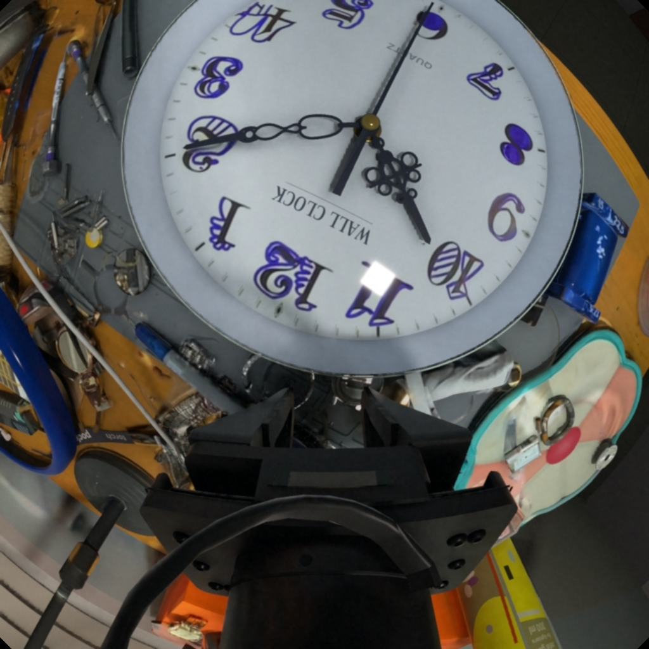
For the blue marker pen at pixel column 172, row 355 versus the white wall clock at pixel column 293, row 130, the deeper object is the blue marker pen.
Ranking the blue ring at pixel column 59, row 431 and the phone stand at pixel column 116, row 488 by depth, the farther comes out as the phone stand.
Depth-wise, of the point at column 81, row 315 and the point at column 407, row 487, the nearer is the point at column 407, row 487.
